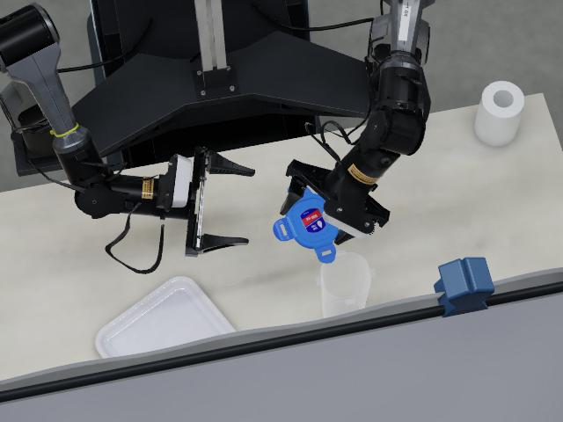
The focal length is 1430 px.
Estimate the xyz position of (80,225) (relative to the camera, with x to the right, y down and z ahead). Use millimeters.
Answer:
(-335, 24, 2383)

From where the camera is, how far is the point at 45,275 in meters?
2.344

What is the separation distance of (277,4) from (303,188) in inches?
23.51

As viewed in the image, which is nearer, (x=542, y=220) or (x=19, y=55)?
(x=19, y=55)

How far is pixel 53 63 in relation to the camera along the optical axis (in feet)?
6.560

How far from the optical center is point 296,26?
2506mm

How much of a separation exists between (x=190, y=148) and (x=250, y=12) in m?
0.323

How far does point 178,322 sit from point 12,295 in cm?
27.5

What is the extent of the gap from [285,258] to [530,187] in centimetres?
43.4

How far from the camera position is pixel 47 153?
2368 mm

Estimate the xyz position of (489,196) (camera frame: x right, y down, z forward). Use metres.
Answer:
(0.350, -0.024, 2.405)

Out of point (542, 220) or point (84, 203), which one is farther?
point (542, 220)

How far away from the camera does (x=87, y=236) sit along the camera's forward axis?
2374 mm

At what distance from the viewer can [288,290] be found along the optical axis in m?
2.331

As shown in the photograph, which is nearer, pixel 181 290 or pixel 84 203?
pixel 84 203

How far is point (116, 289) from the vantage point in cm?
233.3

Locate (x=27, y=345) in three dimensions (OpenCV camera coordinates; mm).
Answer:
(-407, 215, 2291)

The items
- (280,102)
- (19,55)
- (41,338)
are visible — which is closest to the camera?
(19,55)

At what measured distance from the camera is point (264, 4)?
2.542 metres

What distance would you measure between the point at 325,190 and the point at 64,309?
0.533 m

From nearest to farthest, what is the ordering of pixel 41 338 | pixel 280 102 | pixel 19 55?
pixel 19 55 → pixel 41 338 → pixel 280 102

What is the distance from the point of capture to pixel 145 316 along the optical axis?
7.576 ft

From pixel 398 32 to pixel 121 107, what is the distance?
24.88 inches
